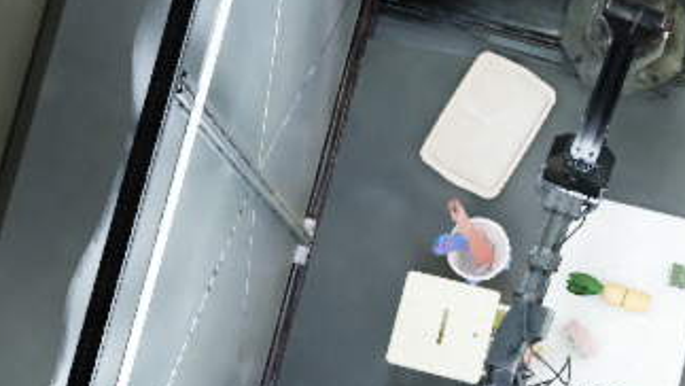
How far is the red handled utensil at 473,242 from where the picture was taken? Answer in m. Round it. 2.4
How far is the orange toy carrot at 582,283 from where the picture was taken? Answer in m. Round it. 2.5
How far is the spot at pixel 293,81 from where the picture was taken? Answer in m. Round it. 2.1
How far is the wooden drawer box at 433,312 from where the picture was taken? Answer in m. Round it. 2.4
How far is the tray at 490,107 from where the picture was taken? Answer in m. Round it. 2.6
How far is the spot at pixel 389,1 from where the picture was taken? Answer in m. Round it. 2.6
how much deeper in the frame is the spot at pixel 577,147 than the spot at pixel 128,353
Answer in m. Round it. 0.9
